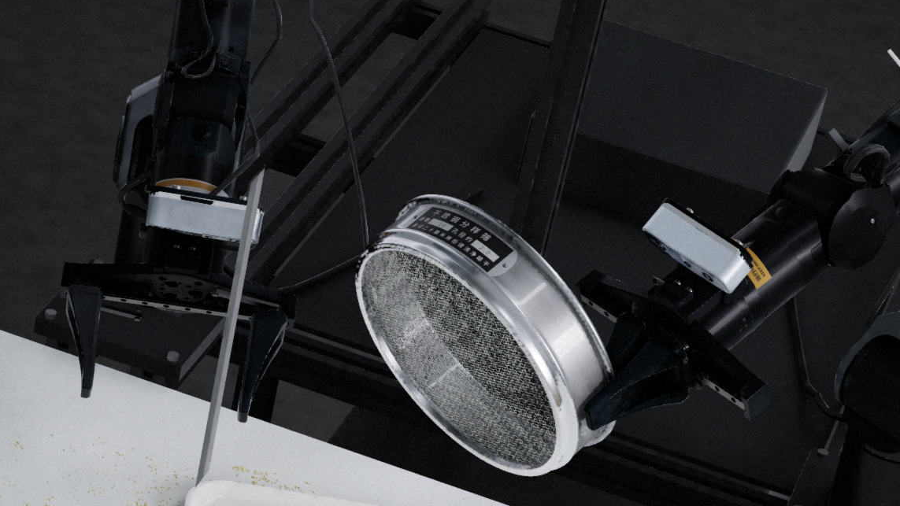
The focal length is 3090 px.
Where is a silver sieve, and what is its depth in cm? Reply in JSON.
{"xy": [464, 225], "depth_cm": 201.9}
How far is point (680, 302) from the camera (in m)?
2.024
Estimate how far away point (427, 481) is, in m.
2.352
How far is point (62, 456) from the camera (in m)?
2.289
